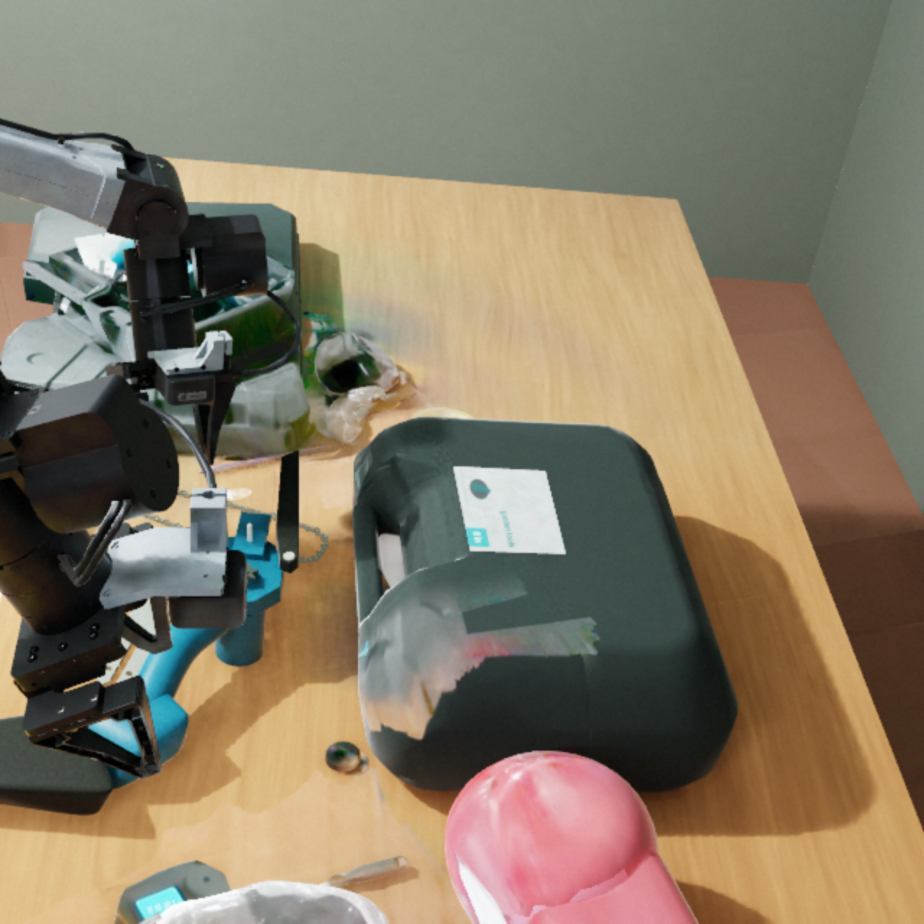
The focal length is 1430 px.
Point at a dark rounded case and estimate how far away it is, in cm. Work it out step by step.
Position in the image: (529, 628)
Endpoints: (356, 604), (704, 604)
Size in the image = 704 - 356 = 348 px
True size ≈ 30.3 cm
Depth = focal length * true size / size in the image = 1430 * 30.3 / 348 = 124.5 cm
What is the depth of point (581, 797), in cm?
103.2
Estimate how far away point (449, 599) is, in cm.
118.8
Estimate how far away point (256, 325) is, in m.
1.586
